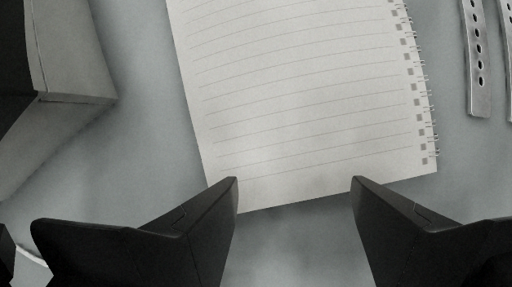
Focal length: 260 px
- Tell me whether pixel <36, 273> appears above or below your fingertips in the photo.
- Pixel <36, 273> appears below the fingertips in the photo.
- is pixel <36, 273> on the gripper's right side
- nope
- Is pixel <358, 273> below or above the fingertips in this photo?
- Pixel <358, 273> appears below the fingertips in the photo.
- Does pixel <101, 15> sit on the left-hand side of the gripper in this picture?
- yep
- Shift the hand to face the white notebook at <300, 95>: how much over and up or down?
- The offset is 0.4 cm to the right and 3.3 cm up.
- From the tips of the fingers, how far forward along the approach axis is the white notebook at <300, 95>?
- I'd say 3.5 cm.
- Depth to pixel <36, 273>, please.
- Approximately 17.8 cm.
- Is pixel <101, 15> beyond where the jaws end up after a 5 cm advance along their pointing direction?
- yep
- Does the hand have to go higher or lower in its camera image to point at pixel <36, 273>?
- Down from the camera's view.
